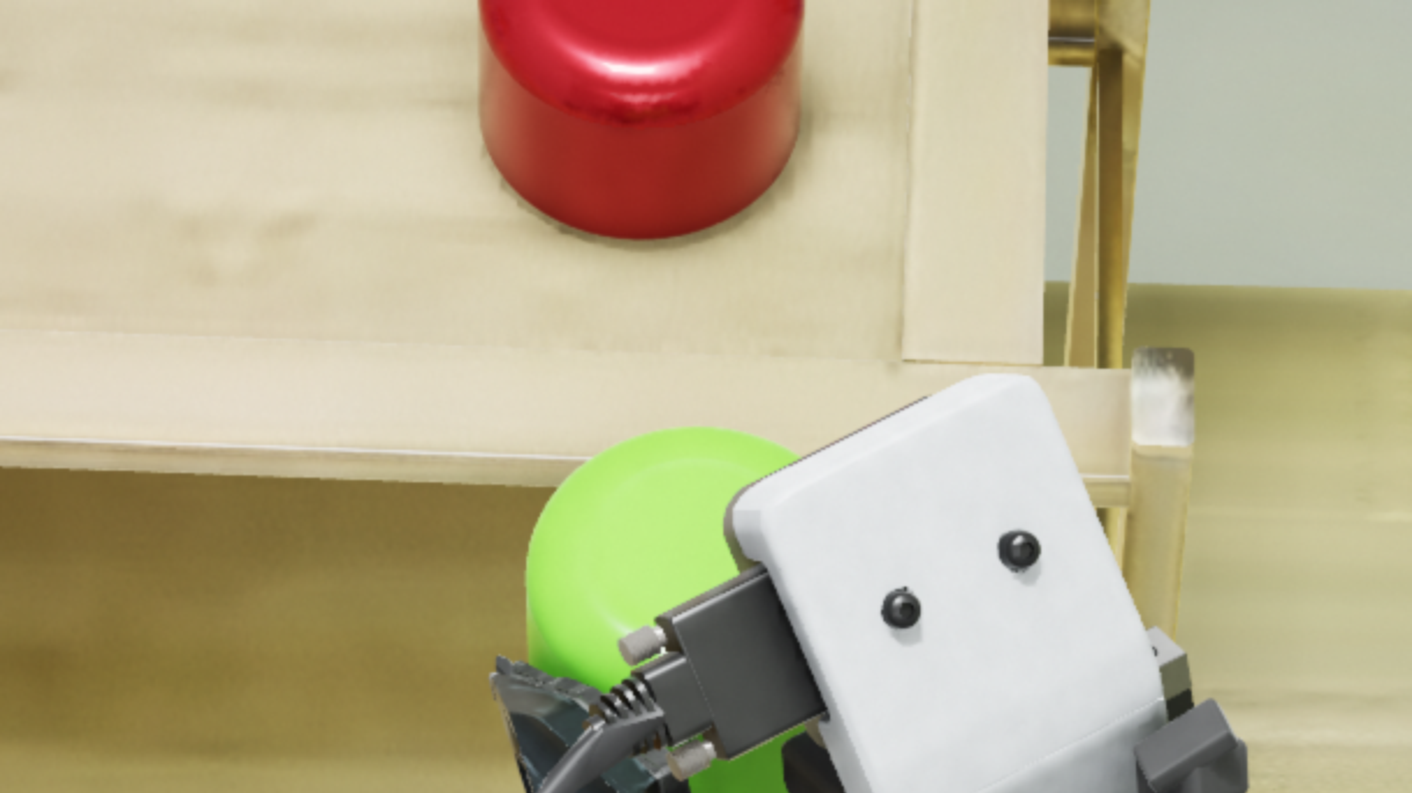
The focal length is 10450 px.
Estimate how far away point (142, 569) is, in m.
1.796
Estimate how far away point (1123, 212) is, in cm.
190.5
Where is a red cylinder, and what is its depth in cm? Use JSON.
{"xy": [555, 168], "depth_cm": 165.1}
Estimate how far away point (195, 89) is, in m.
1.678
